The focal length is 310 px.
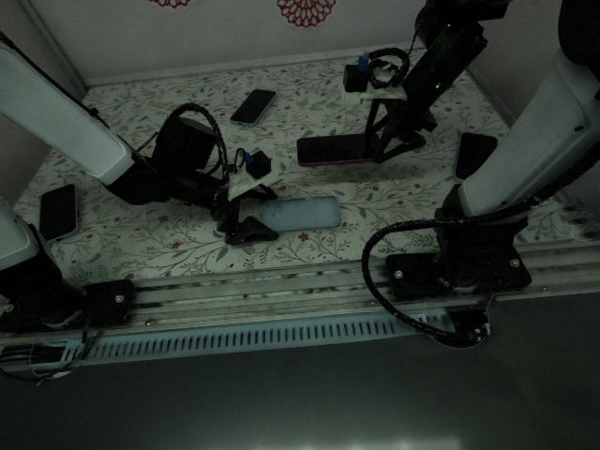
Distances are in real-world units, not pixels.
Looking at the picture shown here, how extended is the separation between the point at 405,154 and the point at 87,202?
0.692 metres

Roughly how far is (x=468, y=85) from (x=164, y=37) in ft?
2.849

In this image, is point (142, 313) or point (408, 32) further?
point (408, 32)

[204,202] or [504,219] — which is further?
[204,202]

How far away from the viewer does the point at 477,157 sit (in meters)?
0.629

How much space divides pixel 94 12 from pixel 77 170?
18.71 inches

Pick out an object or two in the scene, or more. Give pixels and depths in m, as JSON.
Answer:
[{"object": "black phone", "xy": [255, 110], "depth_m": 0.797}]

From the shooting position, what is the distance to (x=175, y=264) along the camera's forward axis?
54.9 cm

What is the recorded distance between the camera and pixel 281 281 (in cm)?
51.1

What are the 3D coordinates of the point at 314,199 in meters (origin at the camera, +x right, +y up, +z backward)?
(0.029, 0.051, -0.608)

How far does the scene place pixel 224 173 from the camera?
41.4 cm

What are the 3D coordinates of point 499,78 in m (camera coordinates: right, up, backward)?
(0.520, 0.383, -0.804)

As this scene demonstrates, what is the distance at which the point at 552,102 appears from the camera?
0.224 metres

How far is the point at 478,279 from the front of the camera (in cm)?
45.2

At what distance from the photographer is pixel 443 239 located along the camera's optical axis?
392mm

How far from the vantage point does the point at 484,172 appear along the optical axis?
0.325 meters

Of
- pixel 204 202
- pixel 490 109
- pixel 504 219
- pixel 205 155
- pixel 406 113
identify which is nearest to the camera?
pixel 504 219

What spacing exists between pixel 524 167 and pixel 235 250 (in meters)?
0.436
